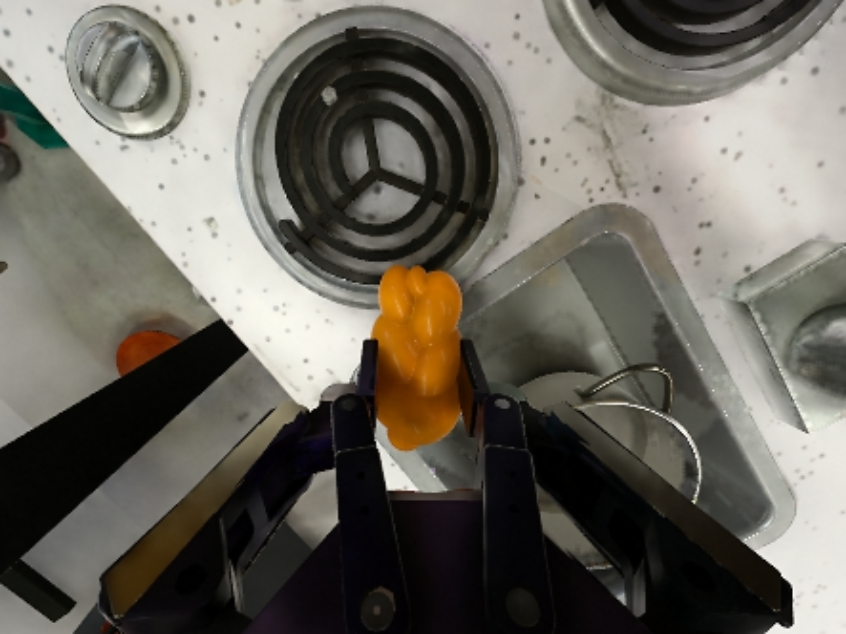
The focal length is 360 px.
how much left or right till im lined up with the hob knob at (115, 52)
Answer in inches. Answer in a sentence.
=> The lateral offset of the hob knob at (115, 52) from the gripper fingertips is 5in left.
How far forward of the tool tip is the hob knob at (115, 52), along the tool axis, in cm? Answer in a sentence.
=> The approach depth from the fingertips to the hob knob at (115, 52) is about 5cm.
